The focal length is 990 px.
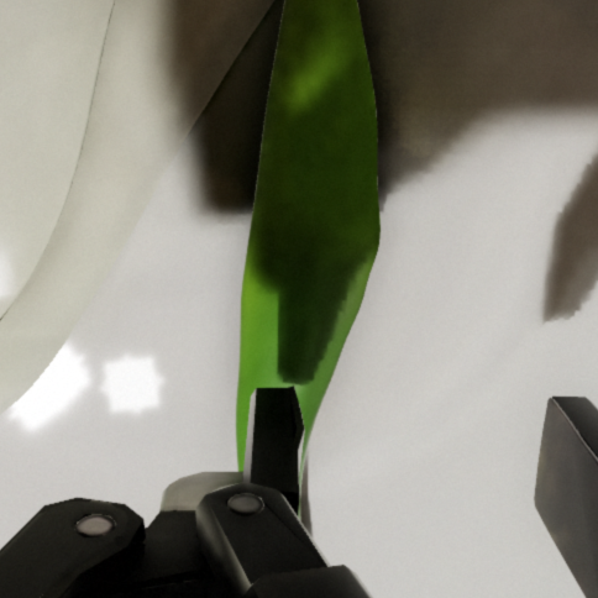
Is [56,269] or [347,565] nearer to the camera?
[56,269]

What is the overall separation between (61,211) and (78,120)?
1.7 centimetres

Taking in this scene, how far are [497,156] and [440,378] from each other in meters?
0.047

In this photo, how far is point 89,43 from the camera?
17.3 centimetres

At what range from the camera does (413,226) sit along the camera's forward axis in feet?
0.643

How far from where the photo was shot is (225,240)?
19.4 centimetres

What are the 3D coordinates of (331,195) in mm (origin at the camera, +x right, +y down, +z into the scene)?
(6, -19, 181)

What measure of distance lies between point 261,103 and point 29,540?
0.101 meters

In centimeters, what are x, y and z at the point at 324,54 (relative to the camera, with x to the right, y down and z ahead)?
(0.4, -4.3, 17.6)

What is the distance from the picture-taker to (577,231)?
7.83 inches

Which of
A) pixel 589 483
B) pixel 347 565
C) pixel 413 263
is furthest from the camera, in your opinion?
pixel 347 565

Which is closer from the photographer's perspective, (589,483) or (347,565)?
(589,483)

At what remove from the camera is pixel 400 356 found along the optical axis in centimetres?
20.5

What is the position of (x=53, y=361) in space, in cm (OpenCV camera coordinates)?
(-5.0, 1.3, 20.0)

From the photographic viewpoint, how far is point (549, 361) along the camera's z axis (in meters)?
0.208

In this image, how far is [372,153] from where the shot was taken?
0.179 metres

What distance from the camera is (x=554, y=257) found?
0.200m

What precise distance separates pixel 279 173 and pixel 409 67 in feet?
0.101

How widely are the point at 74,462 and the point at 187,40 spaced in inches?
3.57

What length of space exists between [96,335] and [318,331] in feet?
0.151

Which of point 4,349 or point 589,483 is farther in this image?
point 4,349

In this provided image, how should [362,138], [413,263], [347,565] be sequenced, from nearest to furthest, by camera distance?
[362,138]
[413,263]
[347,565]

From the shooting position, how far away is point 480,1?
0.182 m
